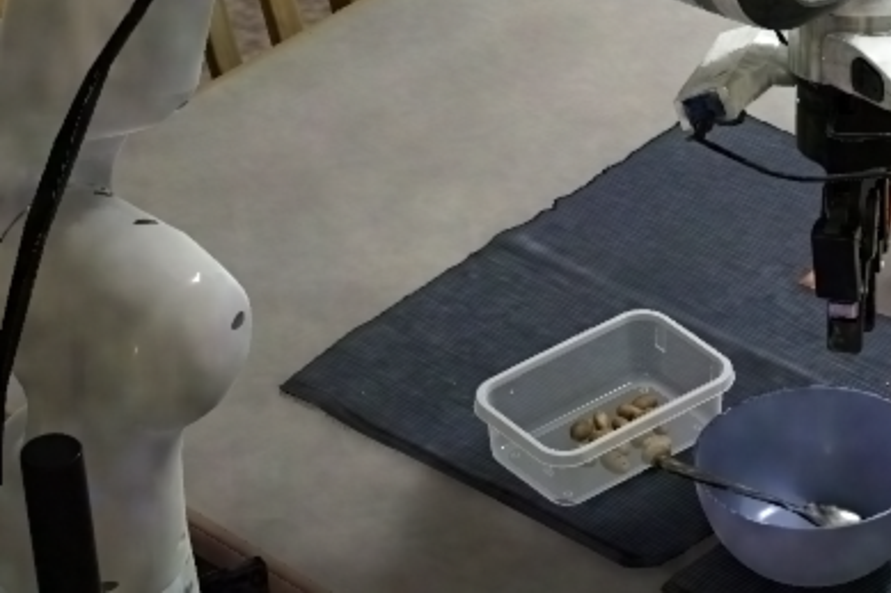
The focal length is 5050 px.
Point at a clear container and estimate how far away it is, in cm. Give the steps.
Pixel: (564, 392)
Endpoints: (496, 459), (715, 350)
Apparent size = sqrt((715 - 496)**2 + (459 - 350)**2) = 245 px
Actual size ~ 15.9 cm
Depth = focal length * actual size / apparent size = 5050 * 15.9 / 245 = 327.7 cm
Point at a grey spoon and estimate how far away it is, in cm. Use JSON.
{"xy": [823, 511], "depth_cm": 316.6}
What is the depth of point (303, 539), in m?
3.203
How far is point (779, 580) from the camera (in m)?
3.116
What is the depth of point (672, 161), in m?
3.554
